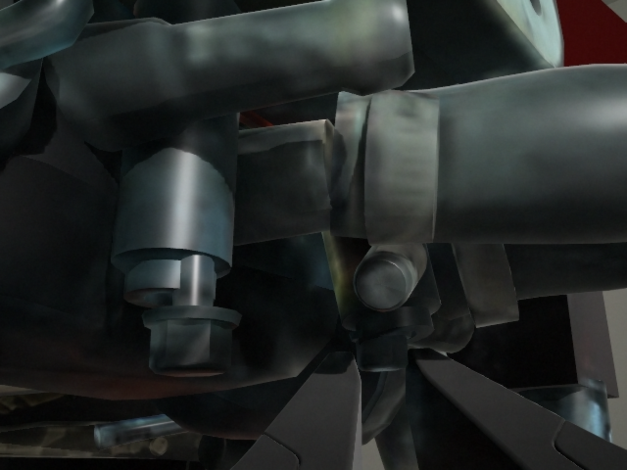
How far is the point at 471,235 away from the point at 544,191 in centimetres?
1.1

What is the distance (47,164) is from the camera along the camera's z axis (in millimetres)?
62

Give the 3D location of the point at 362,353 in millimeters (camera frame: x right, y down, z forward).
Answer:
(8, 20, 102)

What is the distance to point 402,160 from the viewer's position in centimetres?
7.6

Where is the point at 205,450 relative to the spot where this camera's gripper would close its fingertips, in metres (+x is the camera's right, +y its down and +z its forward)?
(-0.034, 0.022, 0.028)

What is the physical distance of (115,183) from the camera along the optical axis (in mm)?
72

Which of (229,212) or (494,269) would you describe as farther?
(494,269)

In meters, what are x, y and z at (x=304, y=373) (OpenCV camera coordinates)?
(-0.002, 0.026, 0.115)

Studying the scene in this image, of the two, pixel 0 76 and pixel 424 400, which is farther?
pixel 424 400

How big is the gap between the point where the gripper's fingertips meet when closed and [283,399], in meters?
0.02

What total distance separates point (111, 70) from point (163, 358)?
0.098 ft

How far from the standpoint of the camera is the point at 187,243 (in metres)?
0.07

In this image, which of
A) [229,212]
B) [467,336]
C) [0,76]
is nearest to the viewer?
[0,76]

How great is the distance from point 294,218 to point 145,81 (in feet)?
0.09

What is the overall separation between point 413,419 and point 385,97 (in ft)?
0.17

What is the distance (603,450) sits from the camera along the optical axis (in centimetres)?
6.4

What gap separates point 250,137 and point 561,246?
60 millimetres

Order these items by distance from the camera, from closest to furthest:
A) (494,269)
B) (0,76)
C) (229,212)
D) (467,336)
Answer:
(0,76), (229,212), (494,269), (467,336)

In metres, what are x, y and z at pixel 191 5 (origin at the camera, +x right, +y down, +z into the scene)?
(-0.015, -0.028, 0.077)

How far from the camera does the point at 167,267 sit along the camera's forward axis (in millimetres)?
67

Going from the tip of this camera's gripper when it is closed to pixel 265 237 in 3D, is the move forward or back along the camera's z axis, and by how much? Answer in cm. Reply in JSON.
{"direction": "back", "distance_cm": 2.0}

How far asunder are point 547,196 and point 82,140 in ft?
0.18

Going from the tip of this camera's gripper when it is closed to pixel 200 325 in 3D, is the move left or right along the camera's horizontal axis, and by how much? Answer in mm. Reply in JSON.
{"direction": "left", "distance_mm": 22}

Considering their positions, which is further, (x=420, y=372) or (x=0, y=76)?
(x=420, y=372)

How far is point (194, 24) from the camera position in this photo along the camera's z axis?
66 mm

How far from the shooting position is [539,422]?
71 mm

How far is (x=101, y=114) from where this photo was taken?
0.215ft
